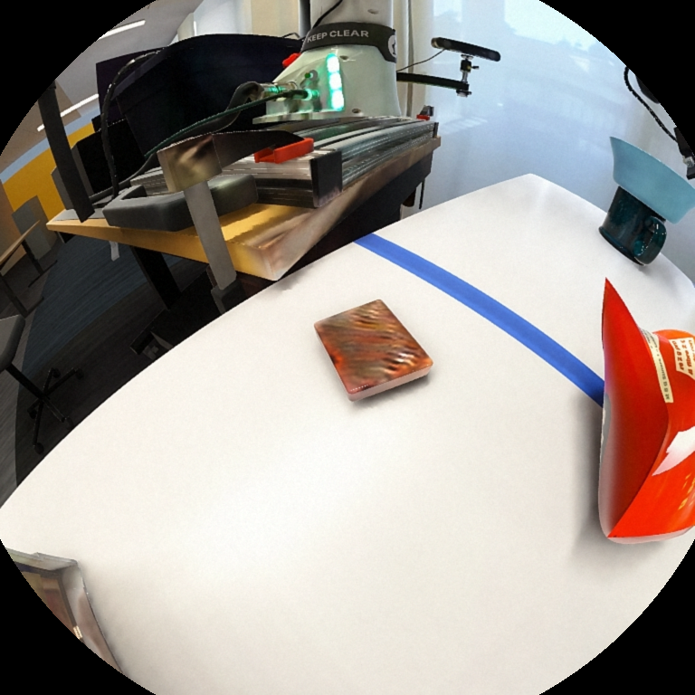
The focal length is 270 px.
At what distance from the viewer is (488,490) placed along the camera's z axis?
96mm

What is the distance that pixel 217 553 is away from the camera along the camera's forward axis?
8.1 cm

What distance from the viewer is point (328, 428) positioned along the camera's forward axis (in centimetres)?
11.8

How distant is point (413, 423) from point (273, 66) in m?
0.555

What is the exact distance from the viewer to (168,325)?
911mm

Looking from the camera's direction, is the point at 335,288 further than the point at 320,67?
No

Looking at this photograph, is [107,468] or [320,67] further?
[320,67]

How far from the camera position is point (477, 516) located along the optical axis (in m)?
0.090

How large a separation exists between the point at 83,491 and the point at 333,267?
224mm

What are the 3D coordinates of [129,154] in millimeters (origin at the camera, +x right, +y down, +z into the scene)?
(-470, -417, 349)

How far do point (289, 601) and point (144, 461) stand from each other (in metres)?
0.096

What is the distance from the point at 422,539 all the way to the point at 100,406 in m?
0.194

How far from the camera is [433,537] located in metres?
0.087

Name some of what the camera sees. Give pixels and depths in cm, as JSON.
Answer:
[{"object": "small brown packet", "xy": [389, 350], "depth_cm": 12.6}]

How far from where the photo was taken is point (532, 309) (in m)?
0.164

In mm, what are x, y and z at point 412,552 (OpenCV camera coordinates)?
(25, 80, 83)

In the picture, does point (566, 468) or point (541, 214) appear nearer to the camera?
point (566, 468)

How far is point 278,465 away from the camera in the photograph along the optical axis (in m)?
0.108
